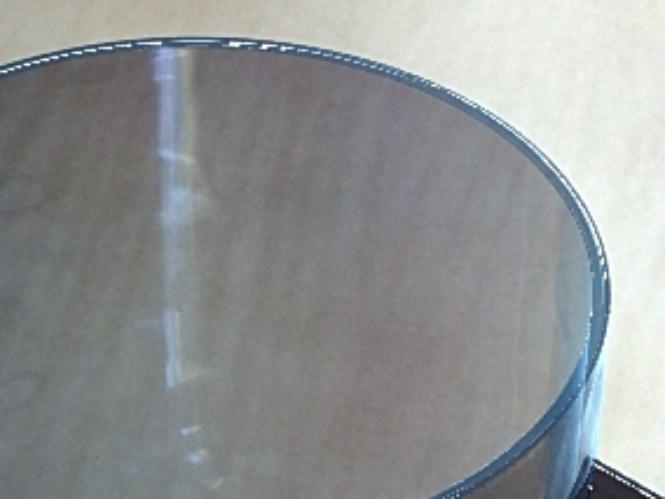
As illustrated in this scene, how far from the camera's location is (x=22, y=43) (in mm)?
551

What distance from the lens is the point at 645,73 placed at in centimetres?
54.5

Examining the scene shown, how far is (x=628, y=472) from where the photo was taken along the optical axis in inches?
18.78

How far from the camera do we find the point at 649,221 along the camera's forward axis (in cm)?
51.8

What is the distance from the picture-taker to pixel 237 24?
55.5 centimetres

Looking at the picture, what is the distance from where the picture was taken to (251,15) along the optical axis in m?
0.56

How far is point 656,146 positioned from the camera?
0.53 metres
